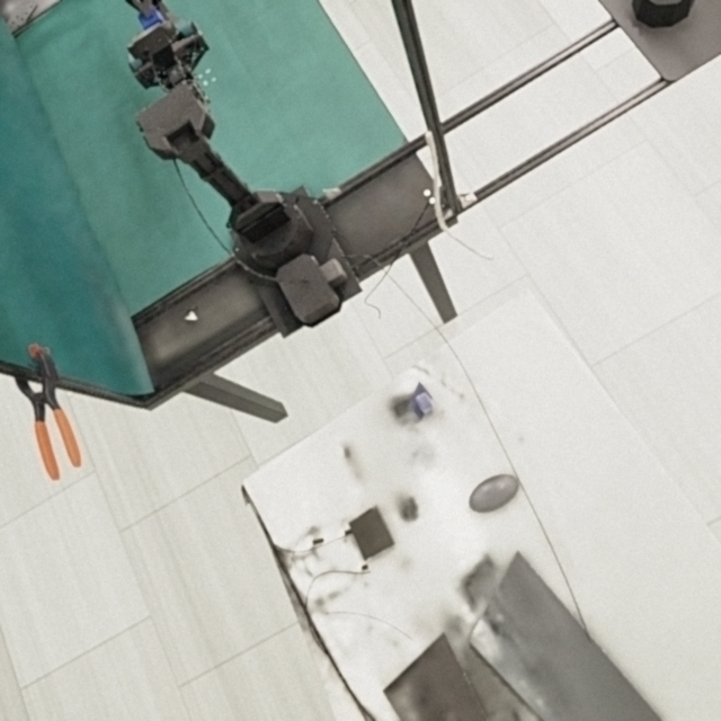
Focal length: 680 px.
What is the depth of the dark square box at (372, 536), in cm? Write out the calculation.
True size ≈ 7.7 cm
Endpoints: (361, 513), (380, 551)
Size in pixels = sqrt((380 - 361)^2 + (551 - 513)^2) = 42 px
Distance = focal length * true size / size in pixels = 680 * 7.7 / 42 = 124.7 cm
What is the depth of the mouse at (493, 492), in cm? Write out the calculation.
True size ≈ 9.5 cm
Endpoints: (474, 512), (512, 475)
Size in pixels = sqrt((512 - 474)^2 + (512 - 475)^2) = 53 px
Distance = focal length * true size / size in pixels = 680 * 9.5 / 53 = 121.9 cm
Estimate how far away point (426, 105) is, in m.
0.964
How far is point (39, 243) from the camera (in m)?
1.337
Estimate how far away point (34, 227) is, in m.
1.352
